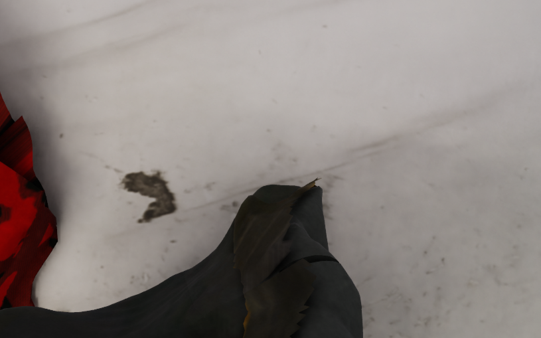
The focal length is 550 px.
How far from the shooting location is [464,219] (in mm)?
277

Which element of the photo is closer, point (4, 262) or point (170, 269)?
point (4, 262)

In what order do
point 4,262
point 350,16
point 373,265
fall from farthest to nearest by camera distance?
point 350,16, point 373,265, point 4,262

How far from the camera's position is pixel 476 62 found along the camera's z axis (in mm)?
304

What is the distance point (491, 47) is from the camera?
30.6 centimetres

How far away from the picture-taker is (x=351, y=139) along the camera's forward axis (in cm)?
29.3

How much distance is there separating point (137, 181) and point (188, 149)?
0.031 meters

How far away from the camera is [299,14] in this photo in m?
0.317

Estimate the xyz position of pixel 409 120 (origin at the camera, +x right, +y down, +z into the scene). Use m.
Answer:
(0.075, -0.026, 0.295)

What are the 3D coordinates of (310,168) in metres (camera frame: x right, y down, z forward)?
(0.021, 0.000, 0.289)

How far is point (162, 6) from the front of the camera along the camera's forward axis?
0.322 metres

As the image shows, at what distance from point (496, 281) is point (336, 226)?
0.083 m

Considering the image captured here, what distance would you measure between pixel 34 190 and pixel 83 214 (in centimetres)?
3.2

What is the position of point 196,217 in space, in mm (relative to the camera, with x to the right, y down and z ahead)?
(-38, 25, 283)

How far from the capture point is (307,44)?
31.1 cm

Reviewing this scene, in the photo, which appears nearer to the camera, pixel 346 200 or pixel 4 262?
pixel 4 262

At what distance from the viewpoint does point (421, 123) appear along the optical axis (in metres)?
0.294

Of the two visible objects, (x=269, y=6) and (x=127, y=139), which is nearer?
(x=127, y=139)

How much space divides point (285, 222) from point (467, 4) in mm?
202

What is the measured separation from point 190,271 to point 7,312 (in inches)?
2.75

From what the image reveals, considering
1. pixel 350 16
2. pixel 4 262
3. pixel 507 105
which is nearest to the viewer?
pixel 4 262

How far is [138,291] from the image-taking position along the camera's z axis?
0.273 meters

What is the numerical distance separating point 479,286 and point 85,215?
201 millimetres
